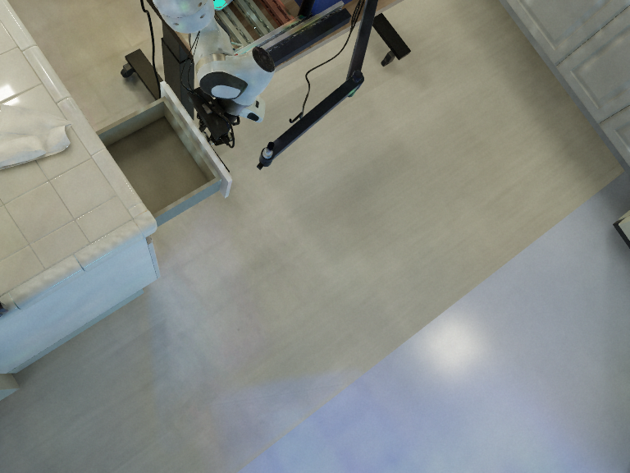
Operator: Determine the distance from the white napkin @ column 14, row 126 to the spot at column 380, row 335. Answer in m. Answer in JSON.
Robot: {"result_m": 1.57}
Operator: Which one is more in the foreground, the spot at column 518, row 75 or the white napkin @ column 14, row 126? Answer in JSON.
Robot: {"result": "white napkin @ column 14, row 126"}
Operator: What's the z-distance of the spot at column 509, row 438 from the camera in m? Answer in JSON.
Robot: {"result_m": 2.42}
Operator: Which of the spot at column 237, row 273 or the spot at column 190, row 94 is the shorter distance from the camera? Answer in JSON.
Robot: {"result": "spot at column 190, row 94"}
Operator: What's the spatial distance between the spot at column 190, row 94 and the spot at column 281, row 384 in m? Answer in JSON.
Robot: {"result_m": 1.27}
